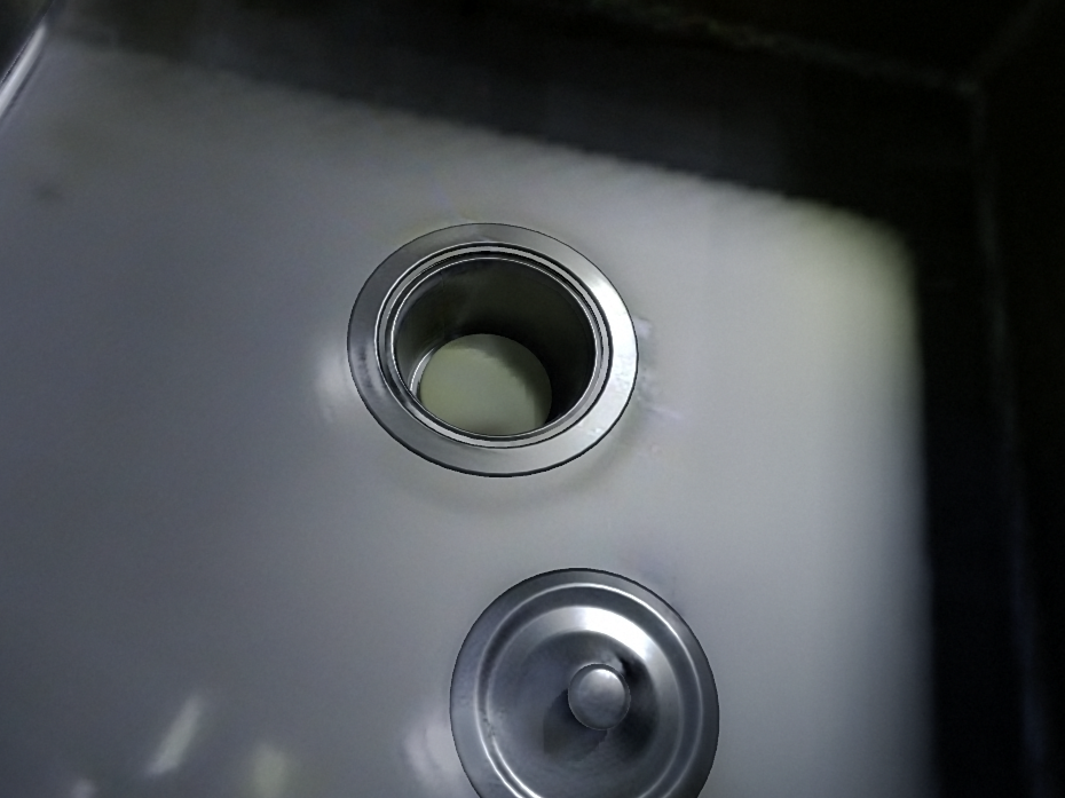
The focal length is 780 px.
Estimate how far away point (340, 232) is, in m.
0.280
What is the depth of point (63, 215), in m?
0.270
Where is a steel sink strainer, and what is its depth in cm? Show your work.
Location: (585, 663)
Endpoints: (448, 712), (718, 712)
Size in the image = 718 − 448 = 270 px
Physical size ≈ 7.8 cm
Depth = focal length × physical size ÷ size in the image = 780 × 7.8 ÷ 270 = 22.5 cm
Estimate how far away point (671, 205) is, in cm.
30.2
